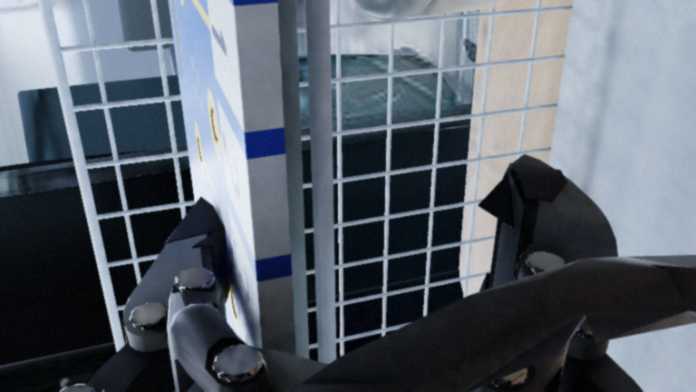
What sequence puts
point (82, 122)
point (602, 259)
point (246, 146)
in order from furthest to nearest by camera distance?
point (82, 122) > point (246, 146) > point (602, 259)

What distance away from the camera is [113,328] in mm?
323

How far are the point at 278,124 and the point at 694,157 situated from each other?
21.6 centimetres

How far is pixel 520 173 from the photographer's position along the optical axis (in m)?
0.152

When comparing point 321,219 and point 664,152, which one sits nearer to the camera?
point 321,219

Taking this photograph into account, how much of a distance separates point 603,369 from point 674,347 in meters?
0.191

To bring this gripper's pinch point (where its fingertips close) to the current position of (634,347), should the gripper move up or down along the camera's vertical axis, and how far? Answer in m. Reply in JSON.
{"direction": "down", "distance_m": 0.065}

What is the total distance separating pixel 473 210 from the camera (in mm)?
365

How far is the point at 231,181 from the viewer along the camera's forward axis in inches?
5.48

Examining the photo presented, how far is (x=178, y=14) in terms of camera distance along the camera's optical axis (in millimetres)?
200

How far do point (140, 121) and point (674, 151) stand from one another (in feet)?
5.463

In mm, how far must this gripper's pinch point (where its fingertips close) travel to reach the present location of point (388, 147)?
141

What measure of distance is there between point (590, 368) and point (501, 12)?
0.219 meters

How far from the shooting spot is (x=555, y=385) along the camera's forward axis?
11.8cm

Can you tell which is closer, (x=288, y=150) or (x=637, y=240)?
(x=288, y=150)

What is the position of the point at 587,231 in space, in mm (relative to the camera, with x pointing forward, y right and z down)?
(138, 50, 7)

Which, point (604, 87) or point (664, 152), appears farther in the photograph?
point (604, 87)

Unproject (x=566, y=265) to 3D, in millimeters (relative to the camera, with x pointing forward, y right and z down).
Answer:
(49, 16, 5)

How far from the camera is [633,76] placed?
292mm

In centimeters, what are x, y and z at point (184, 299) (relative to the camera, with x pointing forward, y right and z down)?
(12.7, -3.1, 2.0)

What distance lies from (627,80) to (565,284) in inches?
10.96

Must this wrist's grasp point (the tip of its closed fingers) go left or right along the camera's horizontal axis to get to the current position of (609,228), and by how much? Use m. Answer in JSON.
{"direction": "right", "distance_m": 0.053}

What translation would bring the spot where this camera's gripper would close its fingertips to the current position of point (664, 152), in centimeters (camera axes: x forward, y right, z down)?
(9.0, 13.4, -2.6)

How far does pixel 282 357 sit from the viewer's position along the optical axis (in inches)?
4.51

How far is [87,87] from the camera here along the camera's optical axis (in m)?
1.745

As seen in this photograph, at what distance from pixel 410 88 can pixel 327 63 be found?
180.6 cm

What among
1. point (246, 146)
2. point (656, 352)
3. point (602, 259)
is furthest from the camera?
point (656, 352)
